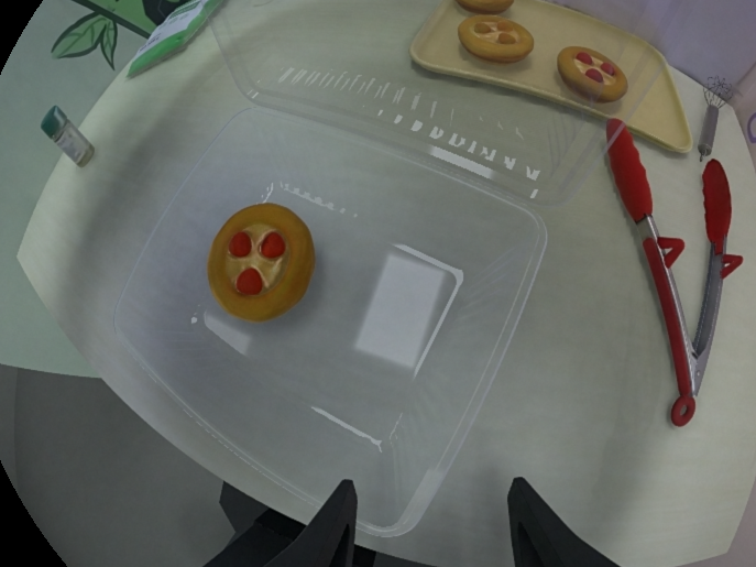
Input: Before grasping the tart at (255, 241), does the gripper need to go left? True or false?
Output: true
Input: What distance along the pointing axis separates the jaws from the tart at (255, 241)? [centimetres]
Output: 11.0
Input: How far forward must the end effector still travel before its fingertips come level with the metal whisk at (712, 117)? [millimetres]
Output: 217
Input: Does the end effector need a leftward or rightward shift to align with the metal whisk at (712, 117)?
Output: right
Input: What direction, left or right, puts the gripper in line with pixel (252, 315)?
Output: left
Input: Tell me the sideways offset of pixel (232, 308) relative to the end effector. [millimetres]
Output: left 111
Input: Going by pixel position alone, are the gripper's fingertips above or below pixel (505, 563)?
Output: above
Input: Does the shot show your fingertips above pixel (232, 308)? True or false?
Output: false
